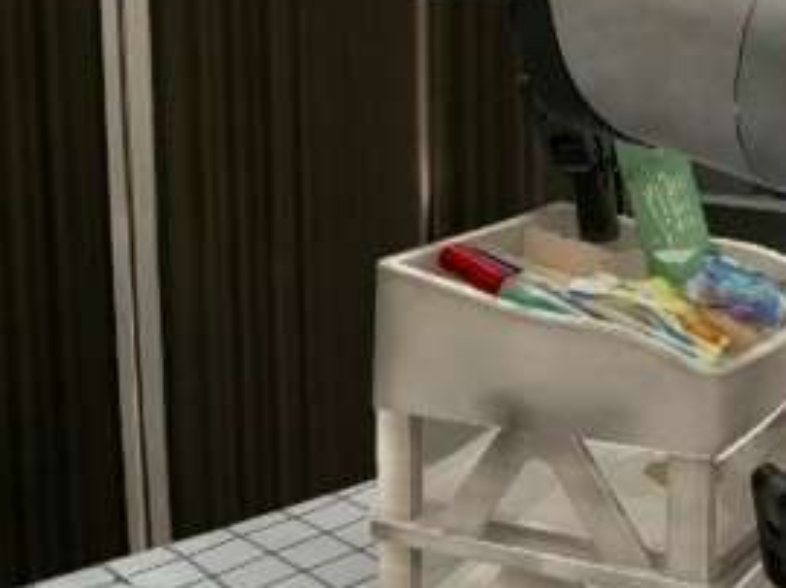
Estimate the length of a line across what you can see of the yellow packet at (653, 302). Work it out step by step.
True size ≈ 6.8 cm
Endpoints: (585, 273), (730, 335)
Size in the image = sqrt((730 - 585)^2 + (335 - 273)^2) = 158 px
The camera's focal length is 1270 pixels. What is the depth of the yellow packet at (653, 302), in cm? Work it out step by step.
Depth = focal length * true size / size in the image = 1270 * 6.8 / 158 = 54.7 cm
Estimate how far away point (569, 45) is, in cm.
42.0
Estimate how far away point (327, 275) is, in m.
1.208
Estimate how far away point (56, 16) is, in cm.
109.7
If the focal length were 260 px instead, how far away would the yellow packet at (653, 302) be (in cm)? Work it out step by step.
Depth = focal length * true size / size in the image = 260 * 6.8 / 158 = 11.2 cm
